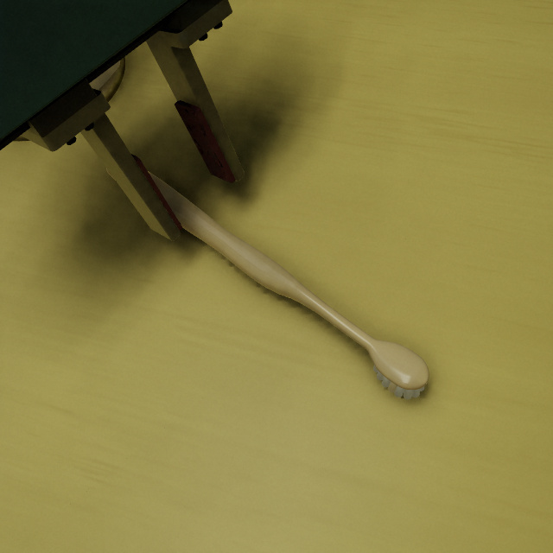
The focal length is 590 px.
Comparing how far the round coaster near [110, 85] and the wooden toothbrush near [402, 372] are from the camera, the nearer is the wooden toothbrush.
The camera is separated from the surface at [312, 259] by 27.1 centimeters.
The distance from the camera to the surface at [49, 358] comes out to 25.8 centimeters.
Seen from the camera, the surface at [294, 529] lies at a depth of 21.5 centimeters.
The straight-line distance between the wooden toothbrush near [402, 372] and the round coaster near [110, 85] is 22.9 centimeters.
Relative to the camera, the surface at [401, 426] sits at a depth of 23.0 centimeters.
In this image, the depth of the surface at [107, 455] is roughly 23.4 centimeters.
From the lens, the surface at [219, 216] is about 28.7 centimeters away.
